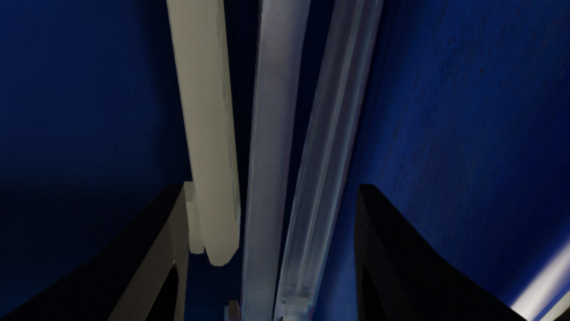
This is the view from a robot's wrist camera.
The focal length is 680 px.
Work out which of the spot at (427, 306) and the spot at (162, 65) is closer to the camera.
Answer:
The spot at (427, 306)
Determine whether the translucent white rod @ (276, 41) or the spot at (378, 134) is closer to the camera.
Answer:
The translucent white rod @ (276, 41)
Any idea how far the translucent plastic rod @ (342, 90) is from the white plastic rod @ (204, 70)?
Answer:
~0.039m
